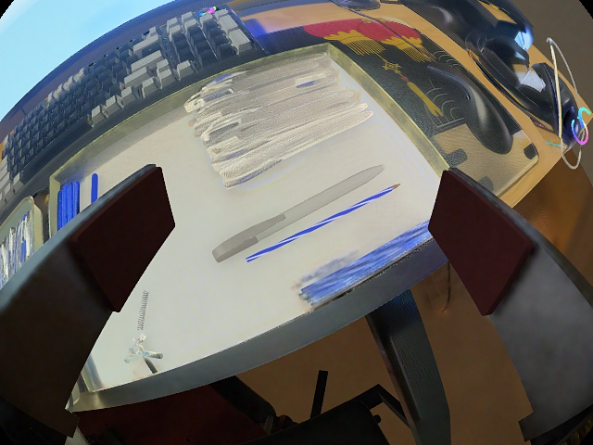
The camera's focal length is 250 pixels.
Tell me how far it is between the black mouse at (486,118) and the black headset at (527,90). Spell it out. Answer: One hundred sixty-four millimetres
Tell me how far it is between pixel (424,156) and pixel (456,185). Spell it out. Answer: One hundred thirty-two millimetres
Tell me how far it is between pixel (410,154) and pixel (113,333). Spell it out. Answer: Two hundred fifty-nine millimetres
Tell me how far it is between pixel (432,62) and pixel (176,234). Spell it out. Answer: Three hundred twenty-seven millimetres
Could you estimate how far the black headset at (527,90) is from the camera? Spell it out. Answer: One hundred ninety-nine millimetres
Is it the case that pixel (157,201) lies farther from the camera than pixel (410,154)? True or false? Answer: False
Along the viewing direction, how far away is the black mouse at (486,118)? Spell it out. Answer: One hundred seventy-two millimetres
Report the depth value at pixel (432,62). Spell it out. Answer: Two hundred twenty-seven millimetres
